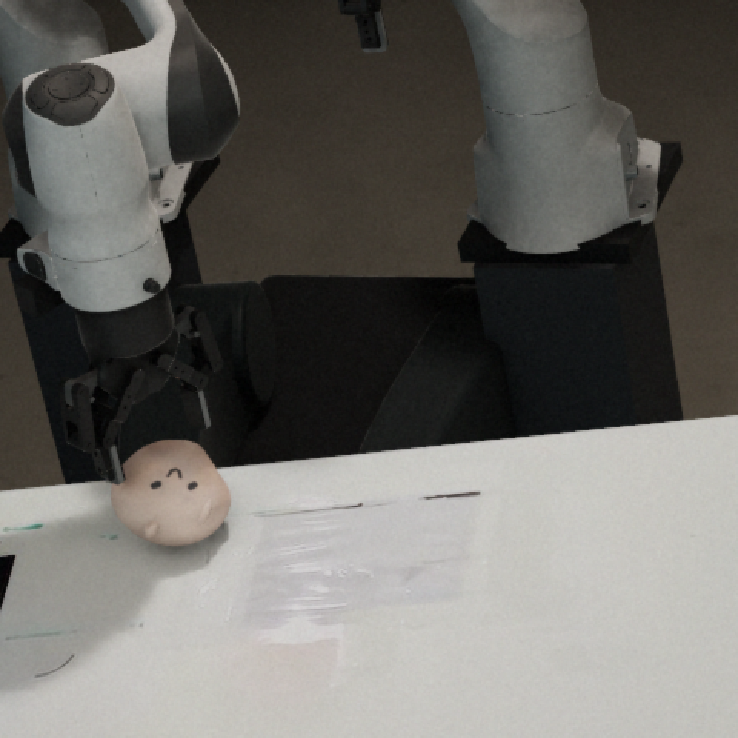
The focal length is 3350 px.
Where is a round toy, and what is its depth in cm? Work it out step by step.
Pixel: (154, 511)
Endpoints: (139, 450), (199, 540)
Apparent size = √((199 - 139)² + (540 - 450)²) = 108 px
Real size ≈ 8.9 cm
Distance = focal length × real size / apparent size = 3350 × 8.9 / 108 = 276.1 cm
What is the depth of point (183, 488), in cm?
268.7
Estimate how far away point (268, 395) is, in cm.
346.9
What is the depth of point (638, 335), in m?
3.25
